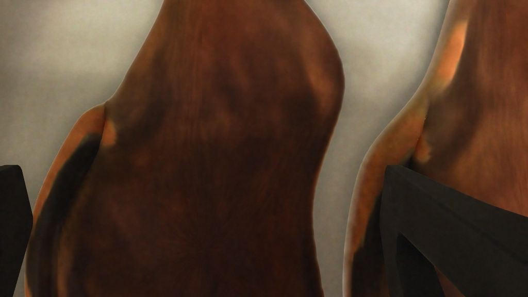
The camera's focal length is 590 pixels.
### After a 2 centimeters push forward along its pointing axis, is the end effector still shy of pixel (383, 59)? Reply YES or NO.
YES

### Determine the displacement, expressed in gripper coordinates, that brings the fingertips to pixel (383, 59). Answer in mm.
right 42 millimeters, up 11 millimeters, forward 44 millimeters

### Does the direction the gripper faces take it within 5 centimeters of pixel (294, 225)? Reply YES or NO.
YES

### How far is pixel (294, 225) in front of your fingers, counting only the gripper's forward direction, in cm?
around 0.7 centimeters

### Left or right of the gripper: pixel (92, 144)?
left

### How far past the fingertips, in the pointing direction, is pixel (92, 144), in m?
around 0.014 meters

